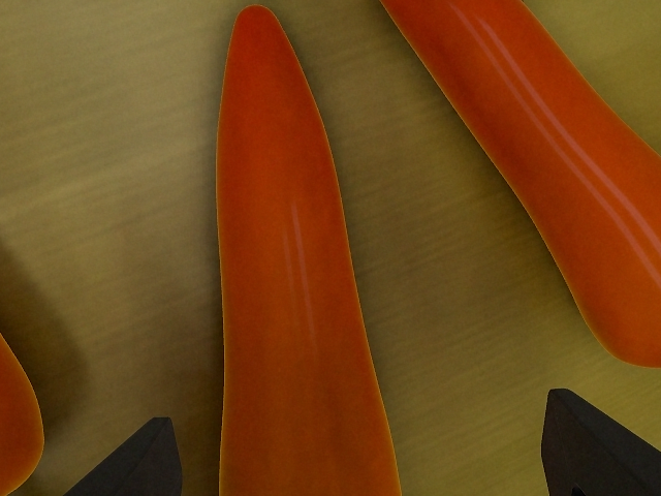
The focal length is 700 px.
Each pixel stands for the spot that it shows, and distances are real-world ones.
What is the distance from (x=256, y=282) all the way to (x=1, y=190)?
0.063 m

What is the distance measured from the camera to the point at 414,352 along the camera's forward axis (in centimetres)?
19.9

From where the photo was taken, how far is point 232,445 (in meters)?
0.160

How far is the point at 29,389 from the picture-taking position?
0.480ft

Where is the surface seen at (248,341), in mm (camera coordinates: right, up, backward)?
(-18, -21, -156)

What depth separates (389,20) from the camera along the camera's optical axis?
0.599 feet

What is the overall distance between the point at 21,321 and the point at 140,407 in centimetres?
3.6

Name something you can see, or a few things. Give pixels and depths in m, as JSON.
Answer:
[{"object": "red-orange carrot", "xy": [286, 209], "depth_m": 0.151}]

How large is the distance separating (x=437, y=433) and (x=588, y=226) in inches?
2.95

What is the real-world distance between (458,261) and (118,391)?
0.322 feet

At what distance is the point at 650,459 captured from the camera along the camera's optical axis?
0.082 meters

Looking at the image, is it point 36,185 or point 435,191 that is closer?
point 36,185

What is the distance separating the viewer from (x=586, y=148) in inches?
6.64

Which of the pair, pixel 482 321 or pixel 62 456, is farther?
pixel 482 321

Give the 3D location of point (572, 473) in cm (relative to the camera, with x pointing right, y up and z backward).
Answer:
(3.4, -3.2, -9.8)

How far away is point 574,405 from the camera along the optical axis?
10.0cm

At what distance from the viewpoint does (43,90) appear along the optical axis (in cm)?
16.0

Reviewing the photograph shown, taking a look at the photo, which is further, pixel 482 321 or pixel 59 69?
pixel 482 321
